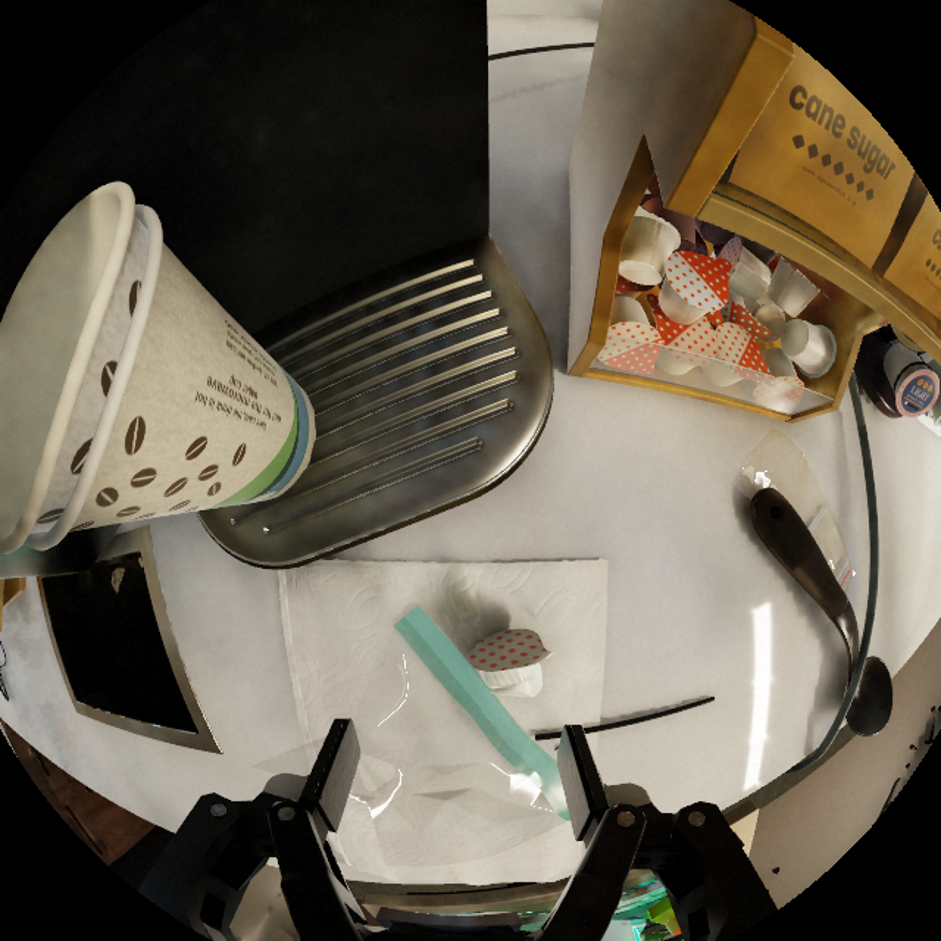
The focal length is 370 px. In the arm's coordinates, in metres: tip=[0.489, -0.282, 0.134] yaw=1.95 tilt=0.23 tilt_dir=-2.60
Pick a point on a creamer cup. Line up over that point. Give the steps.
Creamer cup: pixel (507, 675)
Where the gripper would land: (466, 661)
Gap right in the picture ≈ 0.020 m
Gap up in the picture ≈ 0.004 m
Picture right, in the arm's axes = (cos(yaw), sin(yaw)) = (cos(1.95), sin(1.95)) = (-0.370, 0.929)
Picture up, in the arm's axes = (-sin(yaw), cos(yaw)) = (-0.929, -0.370)
Move = gap right × picture right + gap up × picture up = 0.020 × (-0.370, 0.929) + 0.004 × (-0.929, -0.370) = (-0.011, 0.017) m
Target = tip + move = (0.489, -0.282) + (-0.011, 0.017) = (0.478, -0.265) m
Distance to move = √((-0.011)² + 0.017²) = 0.02025 m
Lined up before moving (within 0.02 m)? 0.02025 ≥ 0.02, so no
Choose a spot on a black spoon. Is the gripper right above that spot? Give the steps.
Black spoon: pixel (794, 559)
Where the gripper would land: (466, 661)
Gap right in the picture ≈ 0.200 m
Gap up in the picture ≈ 0.043 m
Picture right, in the arm's axes = (cos(yaw), sin(yaw)) = (cos(1.95), sin(1.95)) = (-0.370, 0.929)
Picture up, in the arm's axes = (-sin(yaw), cos(yaw)) = (-0.929, -0.370)
Move = gap right × picture right + gap up × picture up = 0.200 × (-0.370, 0.929) + 0.043 × (-0.929, -0.370) = (-0.114, 0.170) m
Target = tip + move = (0.489, -0.282) + (-0.114, 0.170) = (0.375, -0.112) m
Distance to move = √((-0.114)² + 0.170²) = 0.205 m
Lined up (within 0.02 m)? 0.205 ≥ 0.02, so no
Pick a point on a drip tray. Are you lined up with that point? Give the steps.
Drip tray: pixel (419, 408)
Where the gripper would land: (466, 661)
Gap right in the picture ≈ -0.018 m
Gap up in the picture ≈ 0.122 m
Picture right, in the arm's axes = (cos(yaw), sin(yaw)) = (cos(1.95), sin(1.95)) = (-0.370, 0.929)
Picture up, in the arm's axes = (-sin(yaw), cos(yaw)) = (-0.929, -0.370)
Move = gap right × picture right + gap up × picture up = -0.018 × (-0.370, 0.929) + 0.122 × (-0.929, -0.370) = (-0.107, -0.062) m
Target = tip + move = (0.489, -0.282) + (-0.107, -0.062) = (0.382, -0.344) m
Distance to move = √((-0.107)² + (-0.062)²) = 0.124 m
Lined up (within 0.02 m)? 0.124 ≥ 0.02, so no
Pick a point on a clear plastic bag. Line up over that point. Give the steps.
Clear plastic bag: pixel (444, 794)
Where the gripper would land: (466, 661)
Gap right in the picture ≈ -0.011 m
Gap up in the picture ≈ -0.079 m
Picture right, in the arm's axes = (cos(yaw), sin(yaw)) = (cos(1.95), sin(1.95)) = (-0.370, 0.929)
Picture up, in the arm's axes = (-sin(yaw), cos(yaw)) = (-0.929, -0.370)
Move = gap right × picture right + gap up × picture up = -0.011 × (-0.370, 0.929) + (-0.079) × (-0.929, -0.370) = (0.077, 0.019) m
Target = tip + move = (0.489, -0.282) + (0.077, 0.019) = (0.566, -0.263) m
Distance to move = √(0.077² + 0.019²) = 0.079 m
Lined up before moving (within 0.02 m)? 0.079 ≥ 0.02, so no
